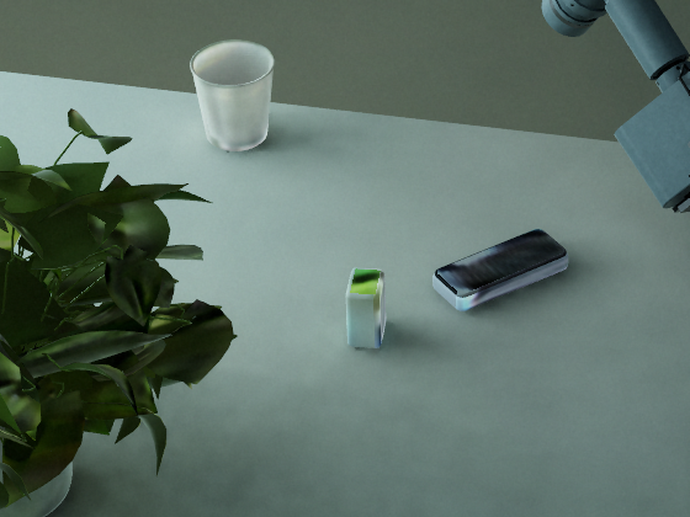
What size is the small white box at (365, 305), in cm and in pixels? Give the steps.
Real span ≈ 7.0 cm
Edges: (365, 268), (365, 346)
Apparent span = 346 − 268 = 78 px
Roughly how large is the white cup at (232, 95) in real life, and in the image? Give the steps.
Real span ≈ 11.0 cm
Edges: (232, 39), (232, 151)
Apparent span = 151 − 39 = 112 px
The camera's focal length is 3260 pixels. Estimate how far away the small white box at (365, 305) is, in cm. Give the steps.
Distance = focal length × real span / apparent span = 3260 × 7.0 / 78 = 292.6 cm
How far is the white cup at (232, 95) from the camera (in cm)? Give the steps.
Distance = focal length × real span / apparent span = 3260 × 11.0 / 112 = 320.2 cm
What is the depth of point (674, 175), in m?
2.939
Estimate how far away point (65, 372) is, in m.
2.648
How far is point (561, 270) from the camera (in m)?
2.990
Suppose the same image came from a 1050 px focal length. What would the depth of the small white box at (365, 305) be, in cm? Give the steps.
Distance = focal length × real span / apparent span = 1050 × 7.0 / 78 = 94.2 cm
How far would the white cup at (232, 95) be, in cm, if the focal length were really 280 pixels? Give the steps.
Distance = focal length × real span / apparent span = 280 × 11.0 / 112 = 27.5 cm
